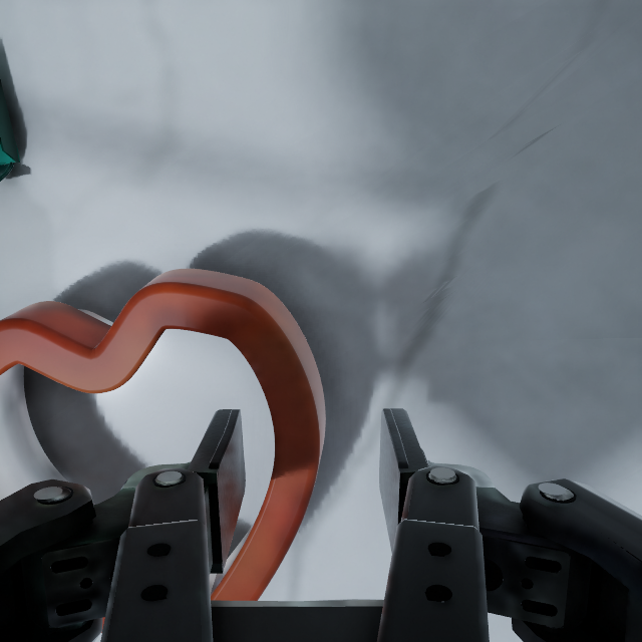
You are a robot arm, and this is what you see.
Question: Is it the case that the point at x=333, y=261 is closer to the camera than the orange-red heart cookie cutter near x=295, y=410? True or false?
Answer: False

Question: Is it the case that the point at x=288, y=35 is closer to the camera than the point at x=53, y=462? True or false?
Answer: True

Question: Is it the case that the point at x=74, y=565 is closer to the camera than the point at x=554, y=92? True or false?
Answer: True

